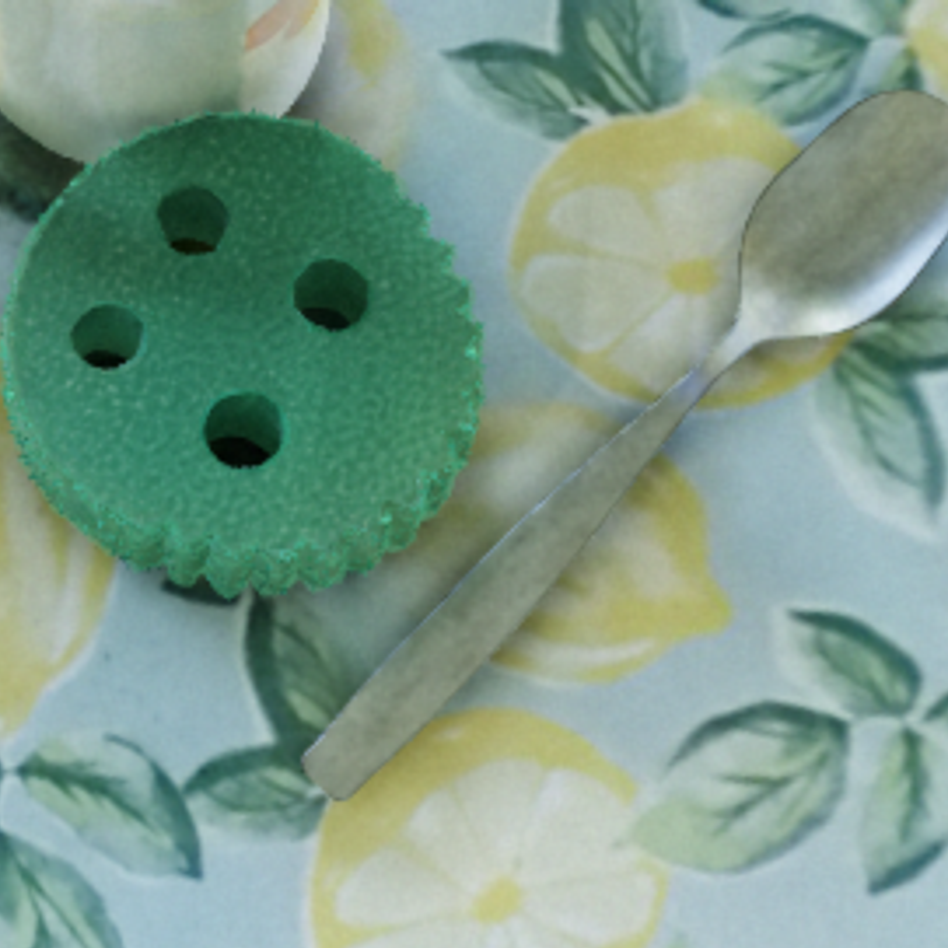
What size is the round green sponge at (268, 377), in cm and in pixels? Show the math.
Real size: about 10.3 cm
Endpoints: (49, 205), (437, 510)
Size in the image = sqrt((437 - 49)^2 + (510 - 205)^2) = 494 px
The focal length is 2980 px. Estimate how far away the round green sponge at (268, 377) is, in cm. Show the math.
Distance = focal length * real size / size in the image = 2980 * 10.3 / 494 = 62.1 cm
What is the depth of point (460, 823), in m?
0.642
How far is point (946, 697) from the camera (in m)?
0.657
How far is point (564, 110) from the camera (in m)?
0.673
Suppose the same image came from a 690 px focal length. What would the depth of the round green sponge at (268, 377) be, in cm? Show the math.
Distance = focal length * real size / size in the image = 690 * 10.3 / 494 = 14.4 cm
